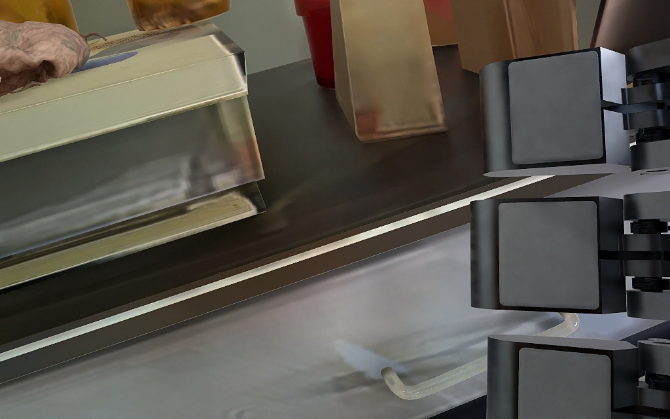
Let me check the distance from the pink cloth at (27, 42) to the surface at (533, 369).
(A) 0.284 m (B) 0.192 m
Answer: A
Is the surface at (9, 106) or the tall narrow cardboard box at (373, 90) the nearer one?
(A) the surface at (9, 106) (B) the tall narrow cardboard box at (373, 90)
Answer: A
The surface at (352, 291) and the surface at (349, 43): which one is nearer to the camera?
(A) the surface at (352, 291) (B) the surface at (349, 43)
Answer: A
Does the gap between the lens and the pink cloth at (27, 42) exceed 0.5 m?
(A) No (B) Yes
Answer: A
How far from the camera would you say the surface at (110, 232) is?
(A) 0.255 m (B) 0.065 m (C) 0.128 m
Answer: A
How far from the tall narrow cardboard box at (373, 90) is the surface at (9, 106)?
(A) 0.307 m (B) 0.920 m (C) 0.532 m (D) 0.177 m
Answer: D
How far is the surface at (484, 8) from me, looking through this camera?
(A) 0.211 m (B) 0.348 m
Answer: B
